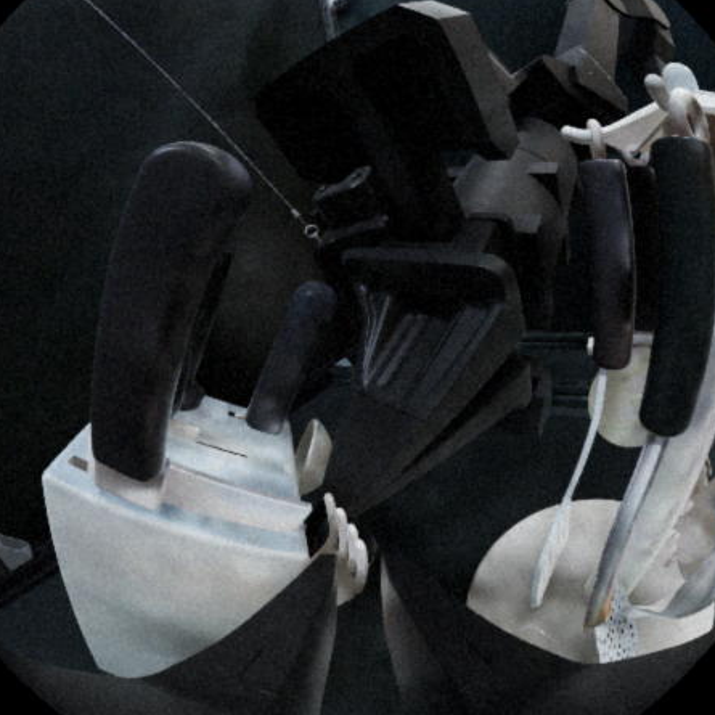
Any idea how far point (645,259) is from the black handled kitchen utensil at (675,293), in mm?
roughly 59 mm

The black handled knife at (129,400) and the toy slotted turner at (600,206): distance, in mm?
roughly 108 mm

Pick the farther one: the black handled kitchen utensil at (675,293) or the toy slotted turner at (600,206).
the toy slotted turner

